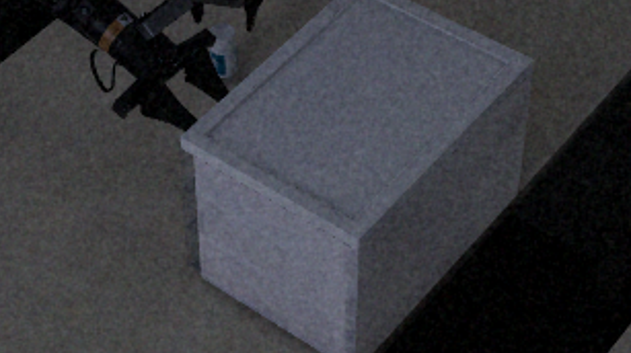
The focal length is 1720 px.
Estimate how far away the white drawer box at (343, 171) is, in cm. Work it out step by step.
Actual size ≈ 42.5 cm
Edge pixels: (231, 295), (472, 31)
Size in pixels = √((472 - 231)² + (295 - 31)²) = 357 px
Distance from the camera = focal length × actual size / size in pixels = 1720 × 42.5 / 357 = 204.8 cm
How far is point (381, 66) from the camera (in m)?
2.016
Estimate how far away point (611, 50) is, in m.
2.341
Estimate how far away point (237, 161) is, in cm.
191.8
